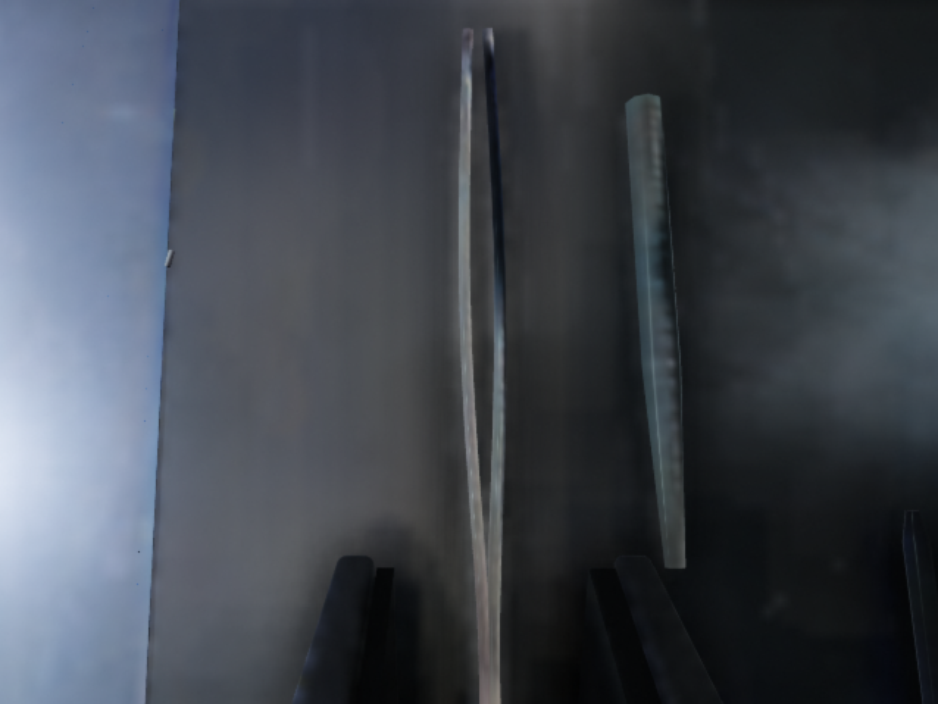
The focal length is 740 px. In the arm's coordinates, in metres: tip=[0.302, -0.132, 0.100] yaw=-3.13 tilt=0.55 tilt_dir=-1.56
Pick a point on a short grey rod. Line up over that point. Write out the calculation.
Short grey rod: at (669, 391)
Spot straight below the gripper: (490, 654)
Gap right in the picture ~ 0.024 m
Gap up in the picture ~ 0.033 m
Picture right, in the arm's axes = (cos(yaw), sin(yaw)) = (cos(-3.13), sin(-3.13)) = (-1.000, -0.012)
Picture up, in the arm's axes = (-sin(yaw), cos(yaw)) = (0.012, -1.000)
Move = gap right * picture right + gap up * picture up = 0.024 * (-1.000, -0.012) + 0.033 * (0.012, -1.000) = (-0.024, -0.033) m
Target = tip + move = (0.302, -0.132) + (-0.024, -0.033) = (0.278, -0.165) m
Distance to move = sqrt((-0.024)**2 + (-0.033)**2) = 0.041 m
Already lined up (within 0.02 m)? 0.041 >= 0.02, so no
